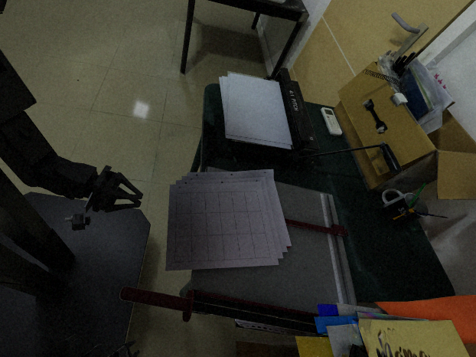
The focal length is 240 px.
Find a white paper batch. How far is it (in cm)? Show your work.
Location: (256, 106)
Opposite edges: (228, 103), (285, 112)
Span in pixels = sqrt((285 - 228)**2 + (112 - 103)**2) = 58 px
True span ~ 22.6 cm
Distance from the camera = focal length * true span / span in pixels = 240 * 22.6 / 58 = 93.5 cm
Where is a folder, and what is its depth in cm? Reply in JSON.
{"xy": [414, 102], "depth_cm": 84.2}
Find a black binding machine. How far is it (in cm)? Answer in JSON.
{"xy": [298, 127], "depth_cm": 81.6}
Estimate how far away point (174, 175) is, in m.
1.566
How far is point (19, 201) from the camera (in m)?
0.513
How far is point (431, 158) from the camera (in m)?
0.713
